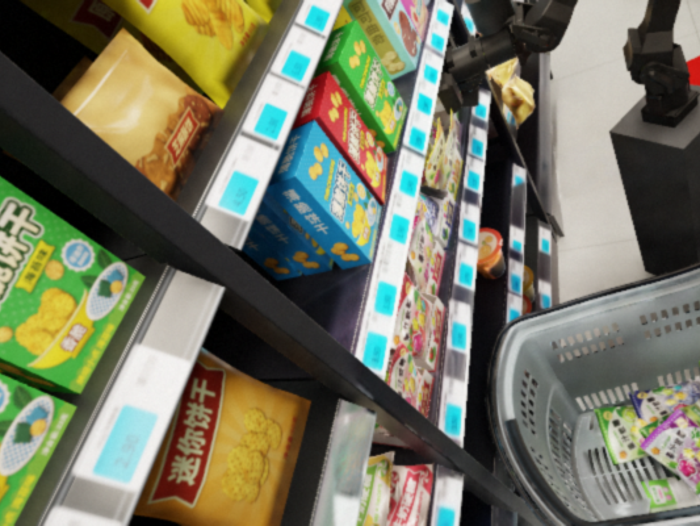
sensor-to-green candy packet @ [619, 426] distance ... 1.014 metres.
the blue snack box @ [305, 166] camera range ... 0.497 metres.
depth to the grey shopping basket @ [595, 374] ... 0.973 metres.
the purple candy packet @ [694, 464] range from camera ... 0.899 metres.
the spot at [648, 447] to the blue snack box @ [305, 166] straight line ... 0.894 metres.
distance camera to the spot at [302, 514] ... 0.434 metres.
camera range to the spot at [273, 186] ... 0.495 metres.
